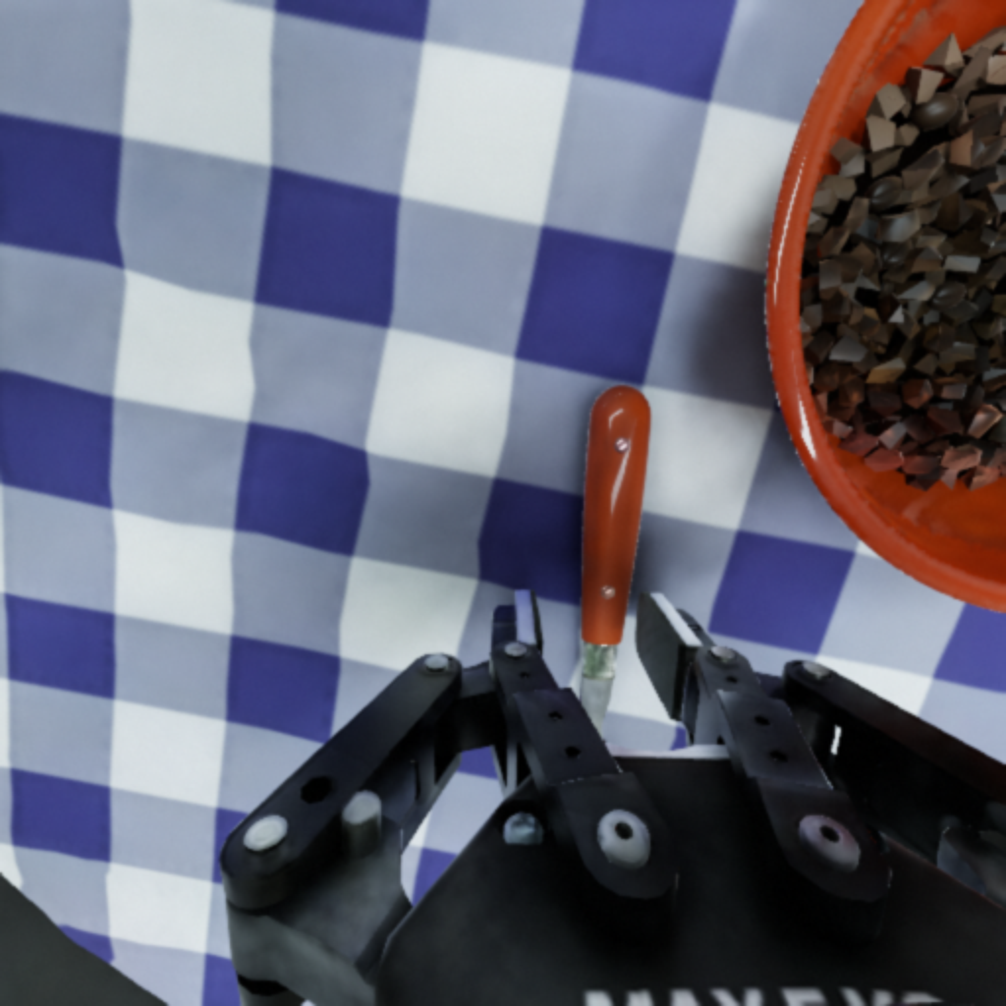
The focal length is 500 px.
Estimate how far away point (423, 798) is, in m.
0.099
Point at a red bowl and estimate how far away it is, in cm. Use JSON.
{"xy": [967, 525], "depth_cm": 14.4}
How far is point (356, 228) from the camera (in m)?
0.156
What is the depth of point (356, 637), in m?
0.188
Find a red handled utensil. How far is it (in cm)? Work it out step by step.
Position in the image: (631, 443)
Opposite edges: (581, 560), (634, 565)
Span in the image = sqrt((634 - 581)**2 + (565 - 560)**2) = 53 px
Actual span ~ 1.8 cm
Depth = focal length * actual span / span in the image = 500 * 1.8 / 53 = 17.0 cm
